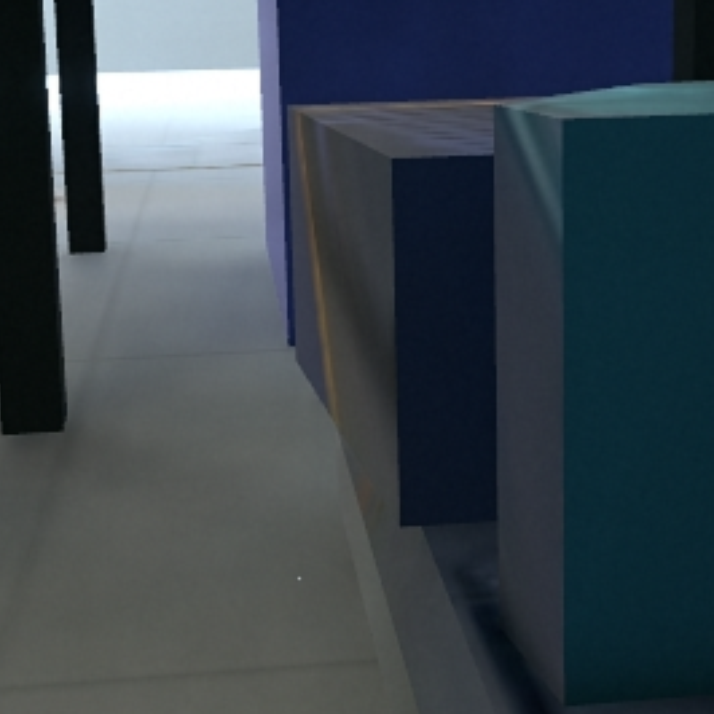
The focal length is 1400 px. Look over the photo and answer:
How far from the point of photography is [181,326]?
1362 millimetres

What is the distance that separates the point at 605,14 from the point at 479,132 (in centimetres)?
82.4

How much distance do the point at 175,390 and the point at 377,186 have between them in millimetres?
751

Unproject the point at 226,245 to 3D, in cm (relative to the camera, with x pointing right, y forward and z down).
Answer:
(-16.5, 177.7, -14.2)

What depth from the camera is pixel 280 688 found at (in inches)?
26.27

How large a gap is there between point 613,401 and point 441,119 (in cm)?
22.4

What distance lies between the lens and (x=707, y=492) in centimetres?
31.0

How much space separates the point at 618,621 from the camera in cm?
31.5

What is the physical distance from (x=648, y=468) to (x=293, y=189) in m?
0.301

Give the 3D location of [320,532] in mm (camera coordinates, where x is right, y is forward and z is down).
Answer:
(-21, 847, 103)

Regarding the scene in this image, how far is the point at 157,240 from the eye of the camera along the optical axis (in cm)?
182.9

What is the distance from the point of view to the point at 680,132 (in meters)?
0.289

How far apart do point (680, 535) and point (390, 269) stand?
0.130 metres

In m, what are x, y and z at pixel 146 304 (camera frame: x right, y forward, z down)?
(-0.218, 1.458, -0.055)

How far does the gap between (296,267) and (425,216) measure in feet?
0.634

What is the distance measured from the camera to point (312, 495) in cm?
90.8

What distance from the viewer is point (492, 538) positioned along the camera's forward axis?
413 mm

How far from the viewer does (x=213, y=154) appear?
9.071 feet
